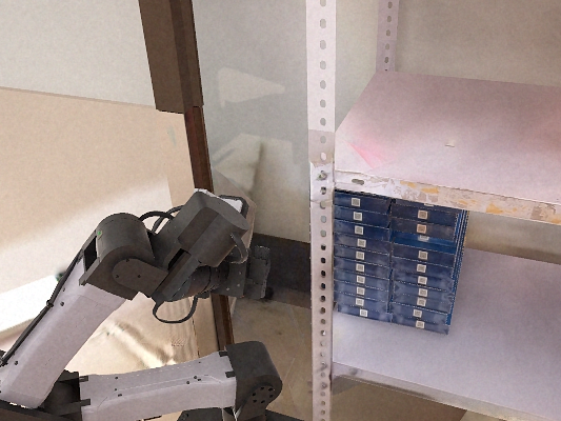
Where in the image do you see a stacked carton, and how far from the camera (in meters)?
(348, 241), 0.983 meters

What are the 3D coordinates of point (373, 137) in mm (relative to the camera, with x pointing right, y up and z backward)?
(138, 109, -858)

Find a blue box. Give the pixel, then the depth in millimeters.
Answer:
(436, 216), 895 millimeters

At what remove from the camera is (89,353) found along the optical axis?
1160mm

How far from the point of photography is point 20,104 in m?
0.863

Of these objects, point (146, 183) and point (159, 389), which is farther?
point (146, 183)

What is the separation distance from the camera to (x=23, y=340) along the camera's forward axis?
0.648 metres

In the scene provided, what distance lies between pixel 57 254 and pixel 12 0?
1.435 feet

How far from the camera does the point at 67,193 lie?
3.050 feet

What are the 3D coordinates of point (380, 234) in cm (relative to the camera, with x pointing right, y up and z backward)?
(16.5, -3.9, -95.0)

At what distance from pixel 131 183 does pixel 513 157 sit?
55.0 centimetres

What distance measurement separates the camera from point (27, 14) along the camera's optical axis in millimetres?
782

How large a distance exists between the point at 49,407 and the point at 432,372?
0.591 meters

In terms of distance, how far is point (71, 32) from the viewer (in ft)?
2.534

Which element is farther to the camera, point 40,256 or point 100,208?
point 40,256

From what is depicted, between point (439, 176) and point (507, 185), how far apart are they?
85mm

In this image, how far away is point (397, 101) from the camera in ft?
3.173

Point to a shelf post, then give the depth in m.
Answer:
(317, 239), 0.850 m

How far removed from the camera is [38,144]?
0.895 meters

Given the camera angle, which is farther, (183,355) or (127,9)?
(183,355)
